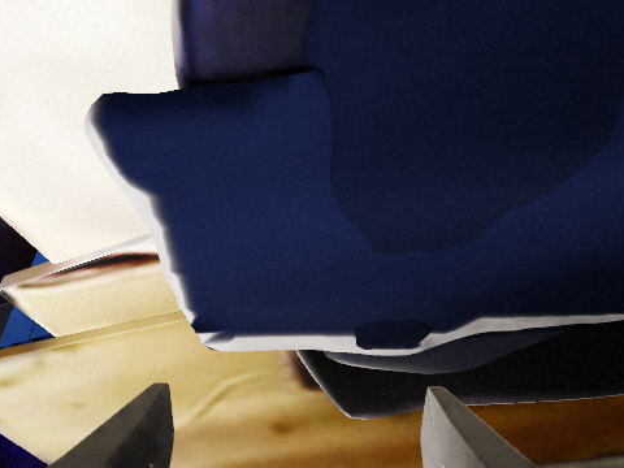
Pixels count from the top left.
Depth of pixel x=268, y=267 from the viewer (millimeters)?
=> Approximately 305 mm.
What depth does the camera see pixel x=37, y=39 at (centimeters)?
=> 28.8 cm, roughly.
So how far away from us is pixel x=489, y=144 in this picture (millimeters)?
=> Its depth is about 245 mm.
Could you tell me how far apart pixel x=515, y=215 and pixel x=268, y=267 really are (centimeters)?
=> Somewhere around 12.5 cm.
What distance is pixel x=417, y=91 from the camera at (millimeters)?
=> Around 223 mm.
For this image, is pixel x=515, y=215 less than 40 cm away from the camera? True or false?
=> true
